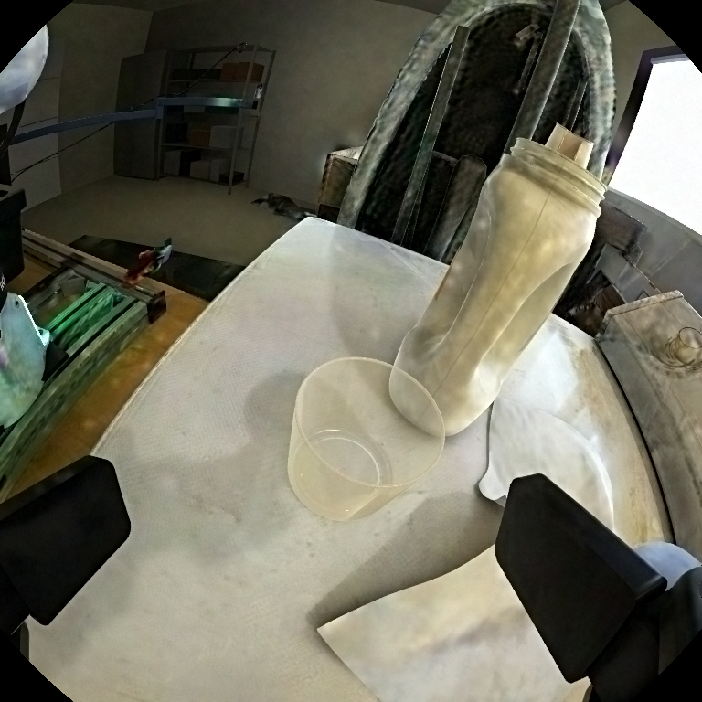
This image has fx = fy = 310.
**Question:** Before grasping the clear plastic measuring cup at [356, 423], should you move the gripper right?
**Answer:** Yes.

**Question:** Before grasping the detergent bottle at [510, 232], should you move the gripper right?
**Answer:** Yes.

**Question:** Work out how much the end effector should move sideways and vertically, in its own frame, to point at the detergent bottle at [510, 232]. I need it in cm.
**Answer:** 9 cm right; 8 cm up.

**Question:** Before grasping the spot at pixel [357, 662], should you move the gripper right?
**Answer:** Yes.

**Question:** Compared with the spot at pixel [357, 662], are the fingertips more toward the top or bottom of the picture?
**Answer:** Top.

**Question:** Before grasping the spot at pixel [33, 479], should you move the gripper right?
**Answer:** No.

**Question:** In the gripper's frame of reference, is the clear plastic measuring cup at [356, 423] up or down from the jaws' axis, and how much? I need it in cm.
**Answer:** 2 cm down.

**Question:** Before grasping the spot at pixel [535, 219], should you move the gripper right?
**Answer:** Yes.

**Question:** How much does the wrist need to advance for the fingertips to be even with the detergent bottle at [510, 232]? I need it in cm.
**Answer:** 7 cm.

